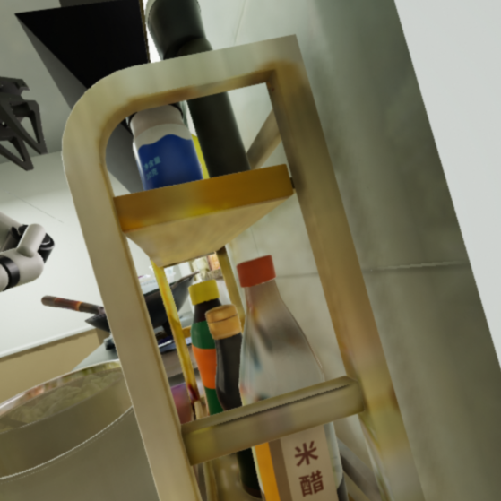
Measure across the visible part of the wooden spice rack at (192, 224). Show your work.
True span ~ 15.0 cm
Edge pixels: (127, 387), (374, 318)
Span in the image = sqrt((374 - 127)**2 + (387 - 318)**2) = 256 px
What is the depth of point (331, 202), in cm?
17.2
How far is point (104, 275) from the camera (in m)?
0.154
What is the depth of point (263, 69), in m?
0.169
